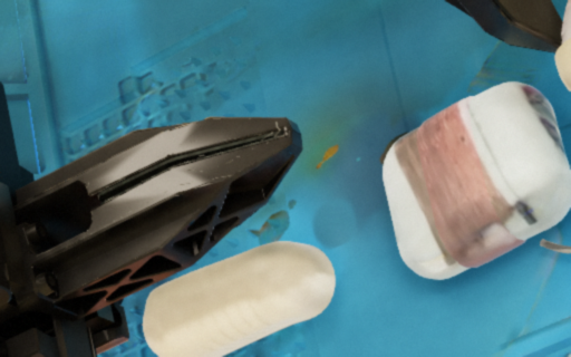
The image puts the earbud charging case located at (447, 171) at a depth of 60 centimeters.
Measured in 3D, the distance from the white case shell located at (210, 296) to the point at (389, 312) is 5 centimeters.
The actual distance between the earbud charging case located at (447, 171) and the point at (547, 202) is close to 3 centimeters.
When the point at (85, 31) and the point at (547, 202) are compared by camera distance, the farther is the point at (85, 31).
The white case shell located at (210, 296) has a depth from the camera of 63 centimeters.
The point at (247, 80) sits 68 centimeters from the camera.
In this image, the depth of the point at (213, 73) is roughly 69 centimeters.
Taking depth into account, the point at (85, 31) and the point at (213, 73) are 6 centimeters apart.
